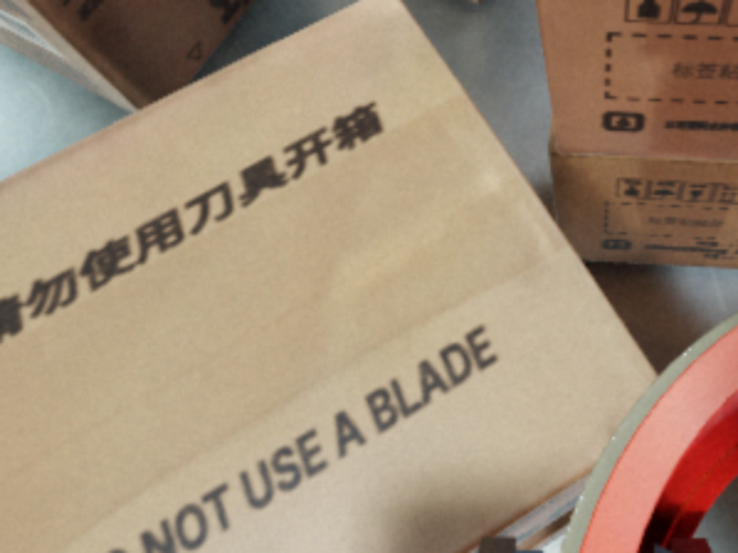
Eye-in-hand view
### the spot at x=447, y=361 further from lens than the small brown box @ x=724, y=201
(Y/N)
N

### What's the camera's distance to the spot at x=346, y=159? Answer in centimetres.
Looks like 17.7 centimetres.

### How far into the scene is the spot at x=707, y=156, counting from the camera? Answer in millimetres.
The spot at x=707, y=156 sits about 275 millimetres away.

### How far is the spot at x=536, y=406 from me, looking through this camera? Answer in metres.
Its depth is about 0.145 metres.

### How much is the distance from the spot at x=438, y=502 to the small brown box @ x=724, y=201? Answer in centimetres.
~23.5 centimetres

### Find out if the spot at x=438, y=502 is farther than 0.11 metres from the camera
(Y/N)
Y

